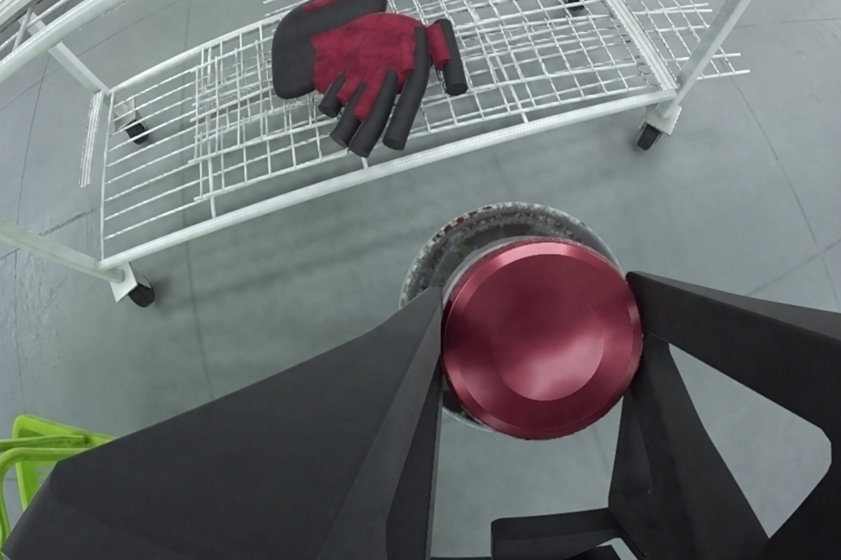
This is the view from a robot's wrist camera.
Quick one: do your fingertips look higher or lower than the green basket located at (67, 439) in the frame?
Higher

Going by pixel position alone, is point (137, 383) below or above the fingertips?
Below

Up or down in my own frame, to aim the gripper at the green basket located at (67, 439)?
Down

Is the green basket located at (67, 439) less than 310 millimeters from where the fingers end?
No

